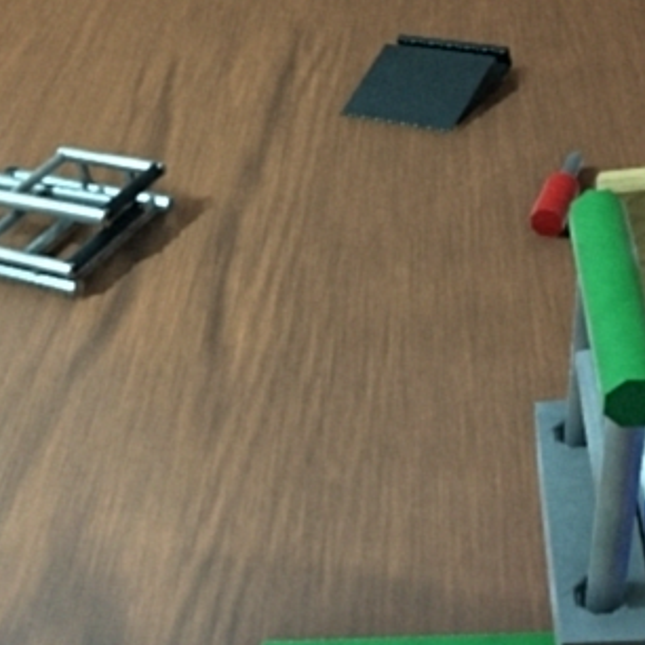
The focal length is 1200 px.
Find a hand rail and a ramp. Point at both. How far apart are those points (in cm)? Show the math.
Hand rail: pixel (622, 340), depth ≈ 21.0 cm
Ramp: pixel (445, 85), depth ≈ 57.4 cm
Offset across the image ≈ 14.4 cm
Depth offset = 57.4 - 21.0 = 36.4 cm
Straight-line distance = √(offset across the image² + depth offset²) = √(14.4² + 36.4²) = 39.1 cm
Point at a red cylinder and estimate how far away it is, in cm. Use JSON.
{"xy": [559, 199], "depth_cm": 47.6}
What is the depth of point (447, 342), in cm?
44.0
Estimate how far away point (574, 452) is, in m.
0.28
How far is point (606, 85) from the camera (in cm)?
56.8
